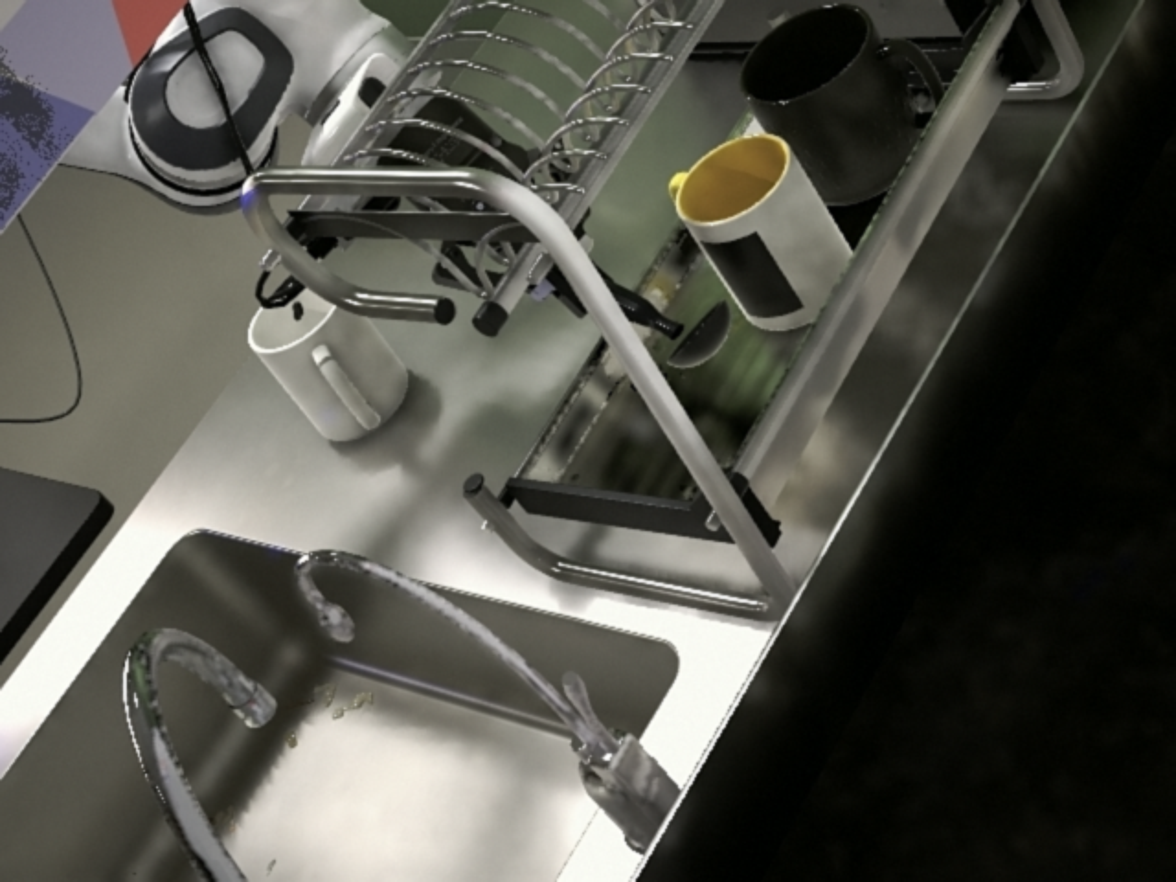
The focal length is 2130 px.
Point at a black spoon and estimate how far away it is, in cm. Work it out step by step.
Location: (706, 342)
Edges: (677, 367), (731, 313)
Size in the image = sqrt((731 - 677)**2 + (367 - 313)**2) = 76 px
Real size ~ 4.9 cm
Distance from the camera = focal length * real size / size in the image = 2130 * 4.9 / 76 = 137.3 cm
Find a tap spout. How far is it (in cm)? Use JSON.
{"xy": [226, 682], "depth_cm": 118.8}
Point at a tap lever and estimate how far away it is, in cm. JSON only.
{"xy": [599, 732], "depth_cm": 116.3}
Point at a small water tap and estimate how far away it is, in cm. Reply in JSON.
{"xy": [629, 796], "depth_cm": 119.0}
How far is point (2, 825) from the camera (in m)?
1.598
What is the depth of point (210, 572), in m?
1.709
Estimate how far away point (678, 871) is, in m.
1.129
